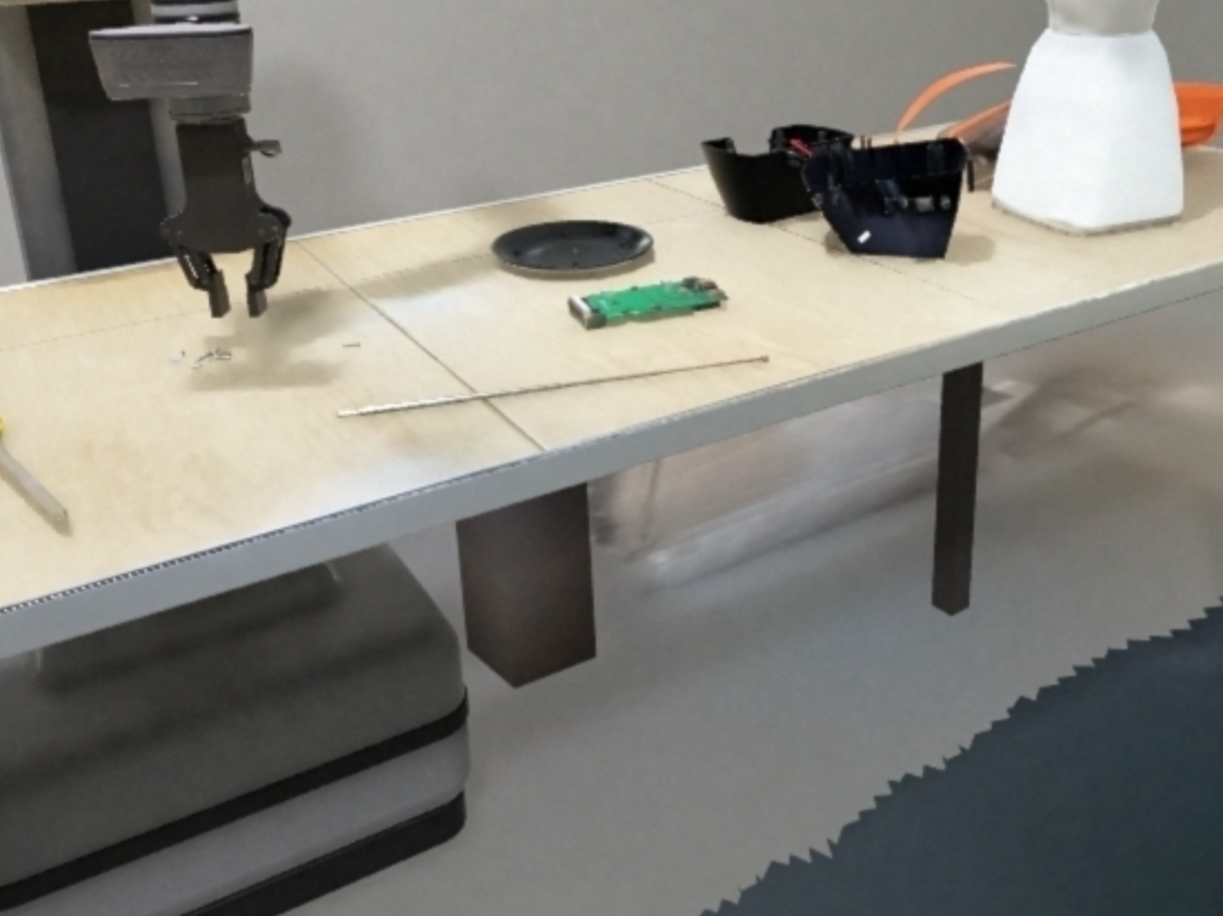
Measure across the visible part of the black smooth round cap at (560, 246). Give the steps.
Real size ≈ 14.9 cm
Edges: (489, 246), (651, 246)
Size in pixels = 651 - 489 = 162 px
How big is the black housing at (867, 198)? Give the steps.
Real size ≈ 12.4 cm
Edges: (813, 198), (960, 198)
Size in pixels = 960 - 813 = 147 px
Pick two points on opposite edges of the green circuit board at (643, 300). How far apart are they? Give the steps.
Real size ≈ 12.1 cm
Edges: (569, 314), (717, 288)
Size in pixels = √((717 - 569)² + (314 - 288)²) = 150 px
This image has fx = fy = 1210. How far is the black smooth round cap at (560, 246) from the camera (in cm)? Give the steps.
Depth = focal length · real size / size in pixels = 1210 · 14.9 / 162 = 111.3 cm
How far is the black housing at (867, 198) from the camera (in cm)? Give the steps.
Depth = focal length · real size / size in pixels = 1210 · 12.4 / 147 = 102.1 cm
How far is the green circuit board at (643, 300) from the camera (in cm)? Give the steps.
Depth = focal length · real size / size in pixels = 1210 · 12.1 / 150 = 97.6 cm
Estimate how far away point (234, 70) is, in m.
0.756
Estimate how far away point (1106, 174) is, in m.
1.106
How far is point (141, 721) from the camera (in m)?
1.159
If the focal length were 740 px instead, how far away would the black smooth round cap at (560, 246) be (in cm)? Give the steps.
Depth = focal length · real size / size in pixels = 740 · 14.9 / 162 = 68.1 cm
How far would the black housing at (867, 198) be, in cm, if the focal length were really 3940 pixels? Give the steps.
Depth = focal length · real size / size in pixels = 3940 · 12.4 / 147 = 332.4 cm
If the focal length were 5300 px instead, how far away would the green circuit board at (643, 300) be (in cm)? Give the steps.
Depth = focal length · real size / size in pixels = 5300 · 12.1 / 150 = 427.5 cm
